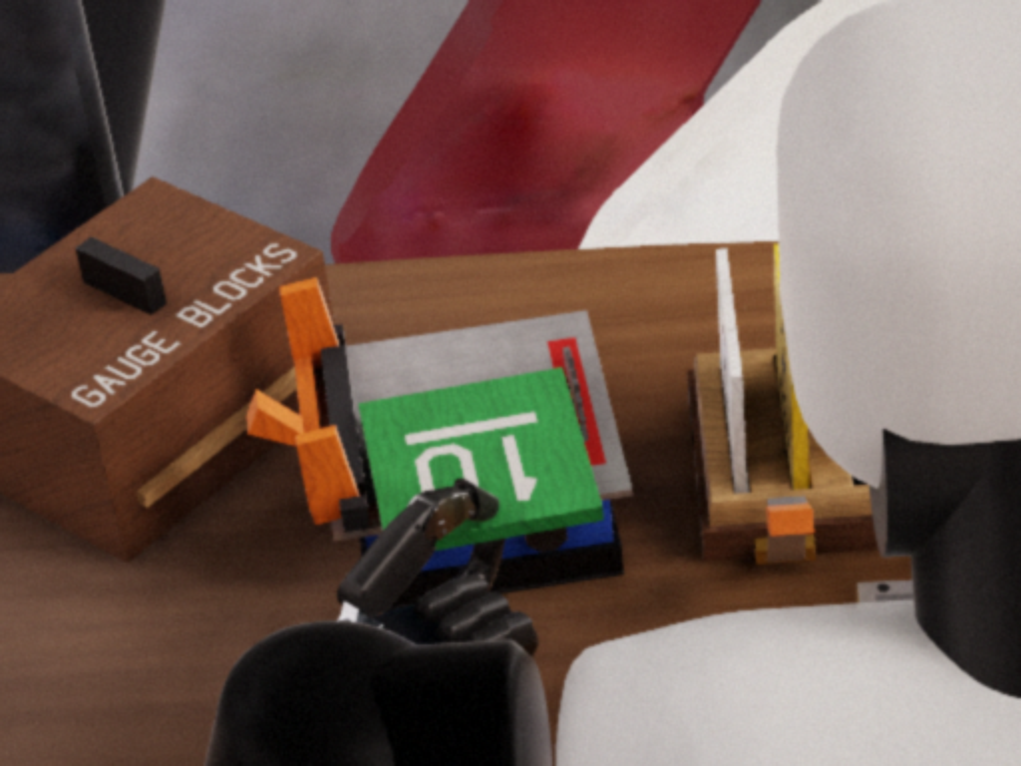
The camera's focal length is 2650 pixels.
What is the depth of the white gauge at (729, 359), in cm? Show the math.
Physical size ≈ 13.7 cm
Edge pixels: (719, 249), (743, 492)
Size in pixels = sqrt((743 - 719)^2 + (492 - 249)^2) = 244 px
Distance = focal length * physical size / size in pixels = 2650 * 13.7 / 244 = 148.8 cm
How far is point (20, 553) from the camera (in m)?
1.50
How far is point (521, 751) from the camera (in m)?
0.88
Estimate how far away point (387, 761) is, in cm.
86.5
